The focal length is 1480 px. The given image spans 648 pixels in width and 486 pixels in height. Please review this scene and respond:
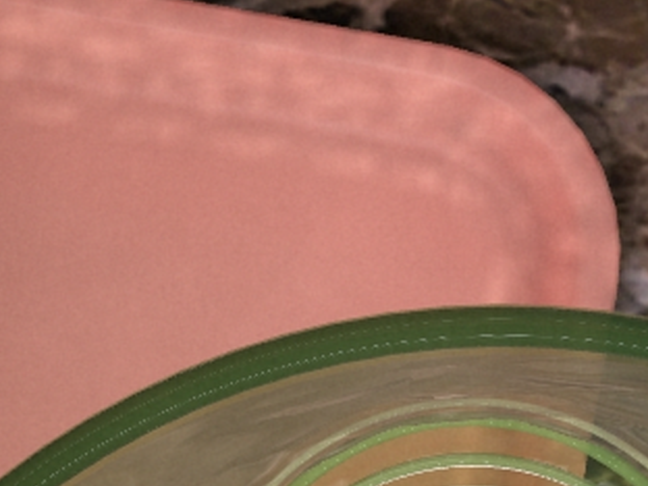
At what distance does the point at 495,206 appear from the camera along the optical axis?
0.23 metres

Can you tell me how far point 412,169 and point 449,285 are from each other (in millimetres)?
19

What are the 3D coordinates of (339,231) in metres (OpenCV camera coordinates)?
(0.003, -0.002, 0.234)

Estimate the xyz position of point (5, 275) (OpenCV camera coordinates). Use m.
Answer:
(-0.051, 0.005, 0.239)

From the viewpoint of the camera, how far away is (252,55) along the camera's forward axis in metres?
0.23

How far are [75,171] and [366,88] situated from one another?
0.05 m

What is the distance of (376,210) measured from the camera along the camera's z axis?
23.4 centimetres

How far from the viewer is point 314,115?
0.23 meters

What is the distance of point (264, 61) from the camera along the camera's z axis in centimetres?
22.7

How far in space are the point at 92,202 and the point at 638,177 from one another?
3.42 inches

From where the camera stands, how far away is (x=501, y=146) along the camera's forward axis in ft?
0.75

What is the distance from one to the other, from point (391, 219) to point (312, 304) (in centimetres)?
1.8

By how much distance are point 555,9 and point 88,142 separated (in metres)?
0.08

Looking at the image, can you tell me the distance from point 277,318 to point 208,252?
1.5 cm

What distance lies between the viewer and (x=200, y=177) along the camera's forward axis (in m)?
0.24

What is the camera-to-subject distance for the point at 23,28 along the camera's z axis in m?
0.23

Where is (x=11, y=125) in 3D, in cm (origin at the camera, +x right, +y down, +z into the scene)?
(-4.9, -1.9, 23.9)

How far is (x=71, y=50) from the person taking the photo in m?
0.23
